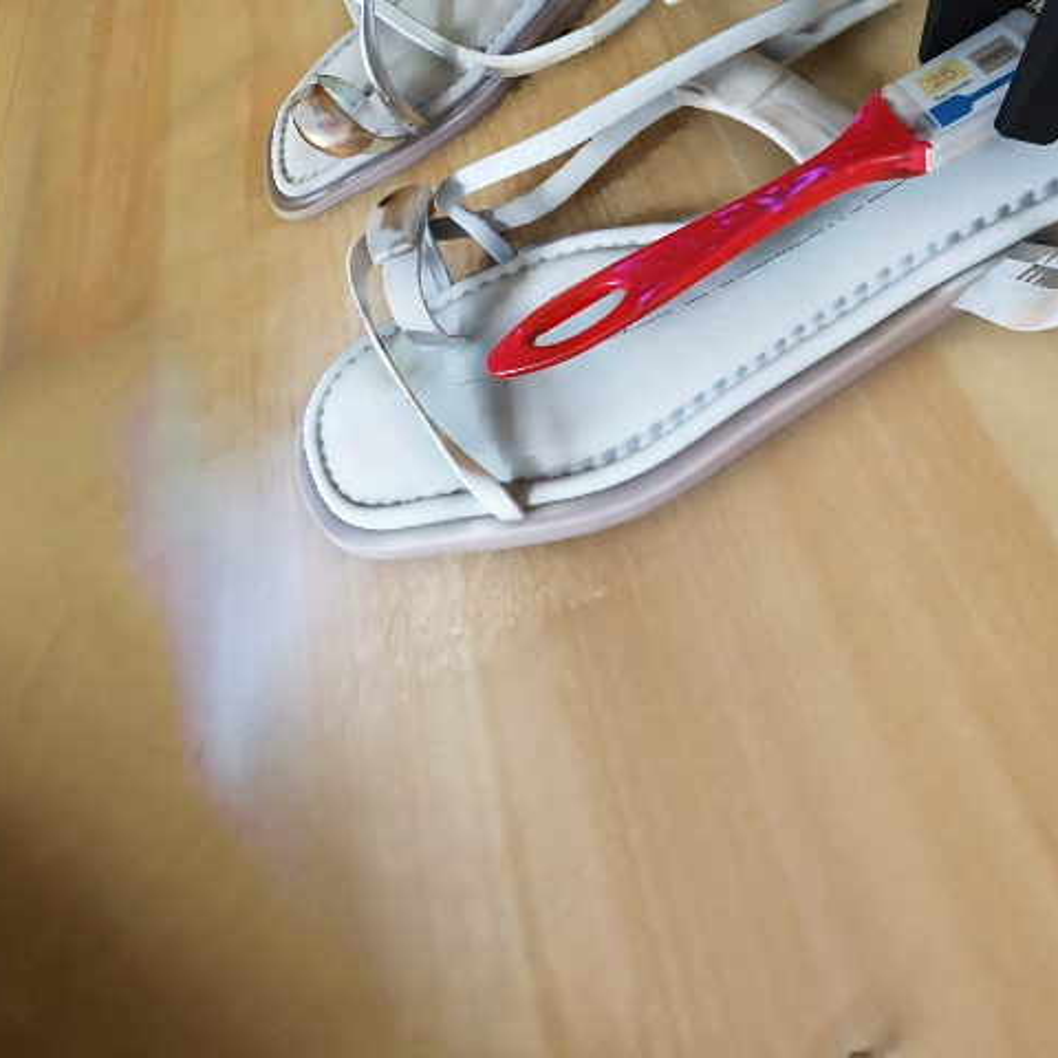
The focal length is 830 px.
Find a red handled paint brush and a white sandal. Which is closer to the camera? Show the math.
Red handled paint brush: pixel (966, 104), depth ≈ 15.9 cm
White sandal: pixel (362, 139), depth ≈ 26.2 cm
Comparison: 15.9 < 26.2
Closer: red handled paint brush
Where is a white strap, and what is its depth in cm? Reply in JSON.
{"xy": [554, 56], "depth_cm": 27.6}
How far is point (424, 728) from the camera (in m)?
0.195
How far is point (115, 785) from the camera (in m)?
0.223
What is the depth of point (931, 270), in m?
0.179
